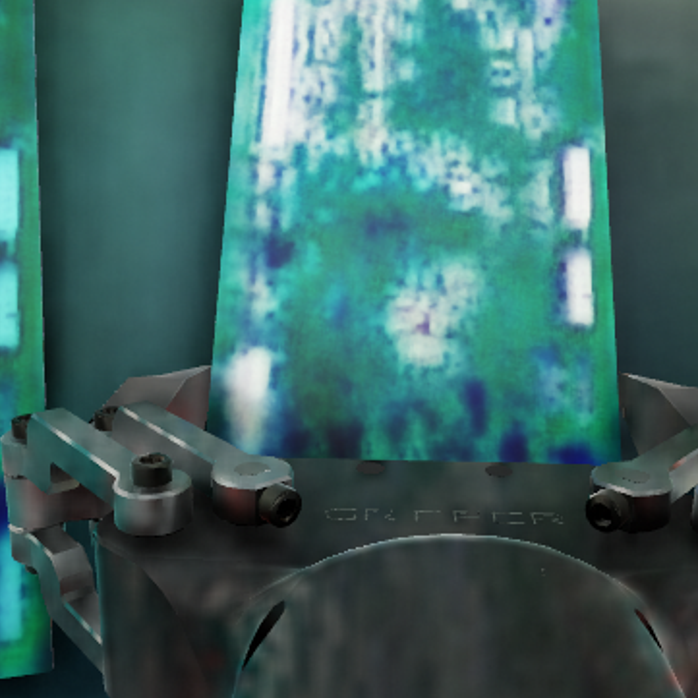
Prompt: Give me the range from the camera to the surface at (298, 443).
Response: 21.3 centimetres.

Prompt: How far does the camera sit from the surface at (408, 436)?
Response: 21.4 centimetres.

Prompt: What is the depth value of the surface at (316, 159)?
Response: 23.6 centimetres.

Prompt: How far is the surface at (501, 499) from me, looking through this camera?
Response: 13.0 centimetres.

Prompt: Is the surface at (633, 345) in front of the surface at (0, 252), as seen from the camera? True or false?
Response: False.

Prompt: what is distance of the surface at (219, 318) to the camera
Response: 22.2 centimetres.

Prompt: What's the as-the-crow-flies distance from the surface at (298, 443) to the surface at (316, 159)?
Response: 7.5 centimetres.

